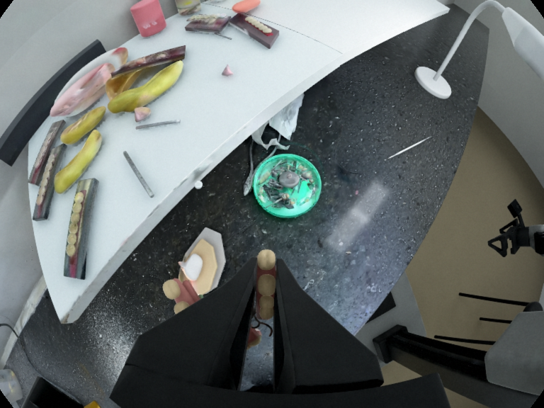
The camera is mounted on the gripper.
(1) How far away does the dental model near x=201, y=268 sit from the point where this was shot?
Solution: Roughly 324mm from the viewpoint.
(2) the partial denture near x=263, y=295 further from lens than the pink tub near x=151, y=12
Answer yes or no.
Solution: No.
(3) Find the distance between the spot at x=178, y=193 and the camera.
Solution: It's roughly 133mm from the lens.
